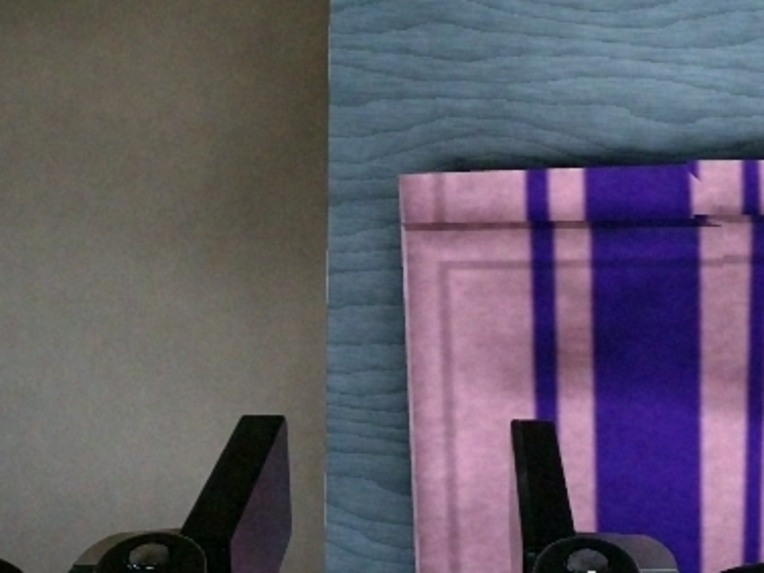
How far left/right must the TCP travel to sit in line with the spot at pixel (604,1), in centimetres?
Right: 3.7 centimetres.

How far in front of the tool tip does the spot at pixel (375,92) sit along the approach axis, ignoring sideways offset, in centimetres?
5.4 centimetres.

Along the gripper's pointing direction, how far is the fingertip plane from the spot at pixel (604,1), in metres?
0.051 metres.

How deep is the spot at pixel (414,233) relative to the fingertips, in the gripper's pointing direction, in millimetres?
36 millimetres.

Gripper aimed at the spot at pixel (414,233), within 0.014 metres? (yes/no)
No.

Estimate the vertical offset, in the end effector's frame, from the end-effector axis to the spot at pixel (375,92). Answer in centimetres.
Up: 5.4 centimetres.

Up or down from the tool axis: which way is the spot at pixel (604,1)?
Up.

